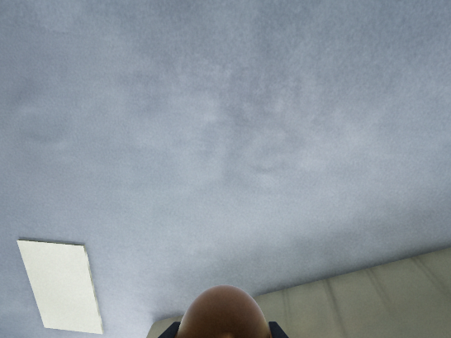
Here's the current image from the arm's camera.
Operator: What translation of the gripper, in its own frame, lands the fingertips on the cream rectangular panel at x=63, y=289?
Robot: Left 16.9 cm; down 6.1 cm; forward 9.8 cm
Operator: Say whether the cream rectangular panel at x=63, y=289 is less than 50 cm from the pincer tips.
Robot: Yes
